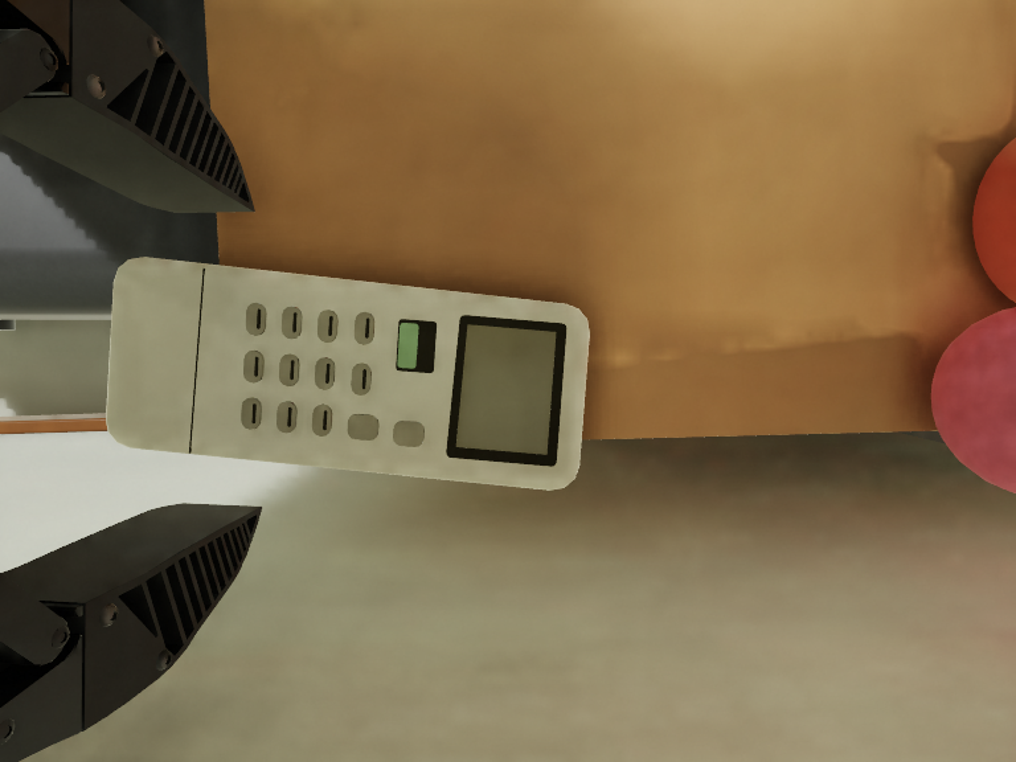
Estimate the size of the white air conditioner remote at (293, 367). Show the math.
Physical size: about 13.8 cm
Opposite edges: (110, 349), (584, 397)
Apparent size = sqrt((584 - 110)^2 + (397 - 349)^2) = 476 px
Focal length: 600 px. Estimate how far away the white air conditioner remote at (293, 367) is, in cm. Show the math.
Distance = focal length * physical size / apparent size = 600 * 13.8 / 476 = 17.4 cm
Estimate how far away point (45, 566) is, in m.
0.119
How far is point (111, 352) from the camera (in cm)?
17.2
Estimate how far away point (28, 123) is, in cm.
11.2
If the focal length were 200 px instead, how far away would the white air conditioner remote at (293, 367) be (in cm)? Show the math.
Distance = focal length * physical size / apparent size = 200 * 13.8 / 476 = 5.8 cm
